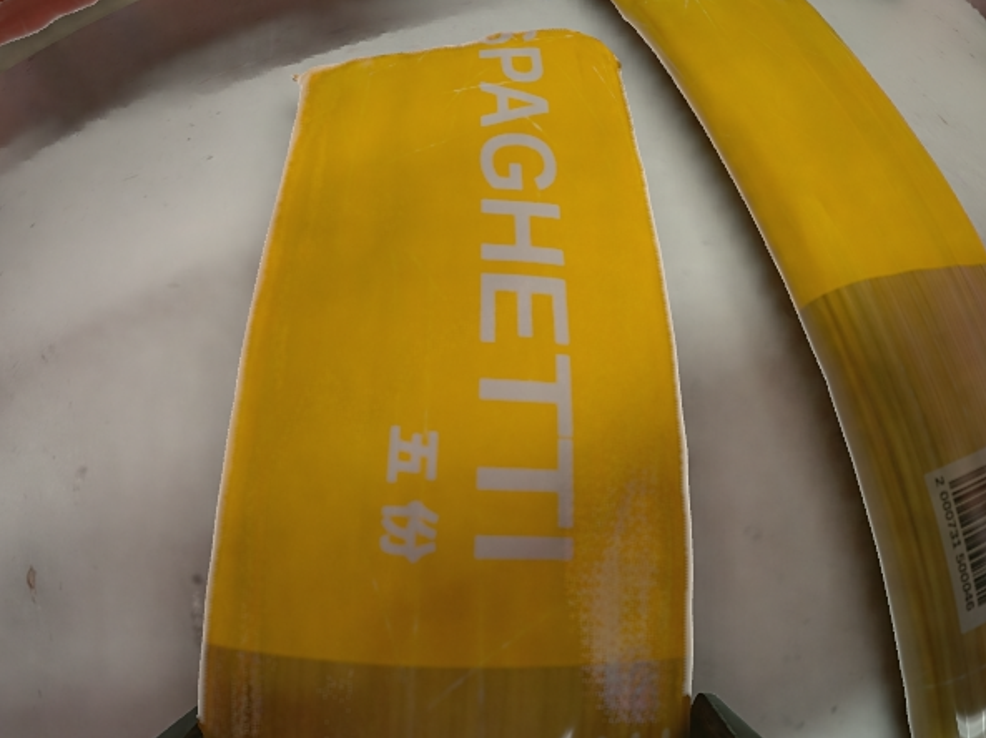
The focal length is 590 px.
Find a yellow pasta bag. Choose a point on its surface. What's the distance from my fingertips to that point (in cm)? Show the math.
Where the fingertips would meet: pixel (451, 734), depth ≈ 9.1 cm
Yellow pasta bag: pixel (502, 728), depth ≈ 7.4 cm
Forward = object depth - fingertip depth = 7.4 - 9.1 = -1.7 cm
Right of the fingertips ≈ 0.7 cm
Down from the fingertips ≈ -1.2 cm
Total distance = sqrt(forward^2 + right^2 + down^2) = sqrt((-1.7)^2 + 0.7^2 + (-1.2)^2) = 2.2 cm
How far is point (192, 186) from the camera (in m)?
0.166
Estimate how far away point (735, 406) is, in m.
0.131
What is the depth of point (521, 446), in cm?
8.9
